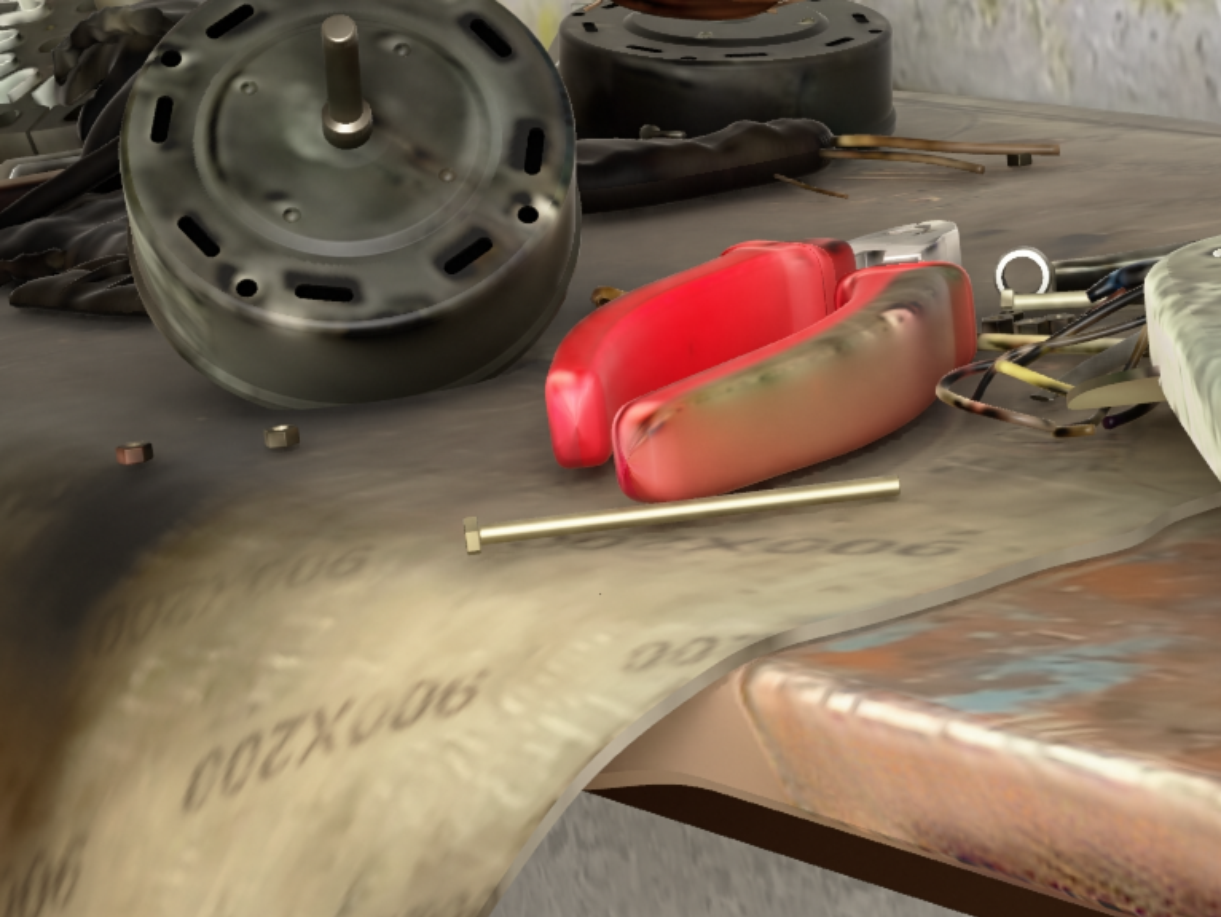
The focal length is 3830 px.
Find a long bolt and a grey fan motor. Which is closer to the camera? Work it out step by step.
Long bolt: pixel (845, 493), depth ≈ 63.9 cm
Grey fan motor: pixel (351, 188), depth ≈ 76.3 cm
Depths: 63.9 < 76.3
Closer to the camera: long bolt
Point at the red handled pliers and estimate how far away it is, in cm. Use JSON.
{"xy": [879, 322], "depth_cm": 67.9}
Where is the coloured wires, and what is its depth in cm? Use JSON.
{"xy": [1118, 281], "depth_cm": 69.8}
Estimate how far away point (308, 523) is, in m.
0.68
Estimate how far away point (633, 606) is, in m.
0.60
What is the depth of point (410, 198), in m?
0.76
